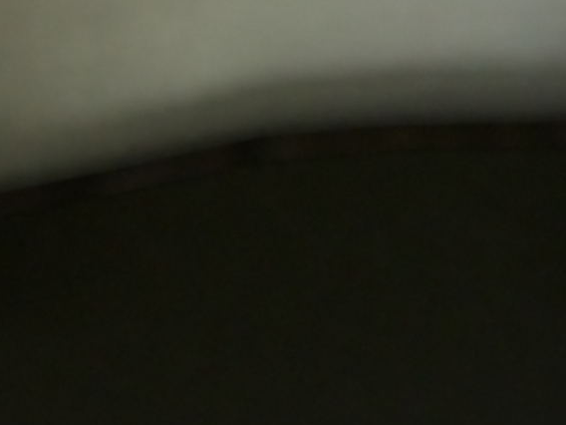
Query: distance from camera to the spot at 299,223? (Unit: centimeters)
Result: 7.0cm.
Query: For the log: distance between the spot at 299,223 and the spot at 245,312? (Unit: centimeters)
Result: 1.3cm.
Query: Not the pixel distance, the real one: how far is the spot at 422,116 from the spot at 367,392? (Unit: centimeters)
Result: 3.5cm.
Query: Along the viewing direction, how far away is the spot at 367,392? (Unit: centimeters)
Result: 8.8cm.
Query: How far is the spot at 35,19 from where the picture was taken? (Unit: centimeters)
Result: 6.0cm.
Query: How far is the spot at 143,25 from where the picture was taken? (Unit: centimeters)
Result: 6.1cm.
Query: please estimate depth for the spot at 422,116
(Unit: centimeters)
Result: 6.8cm.
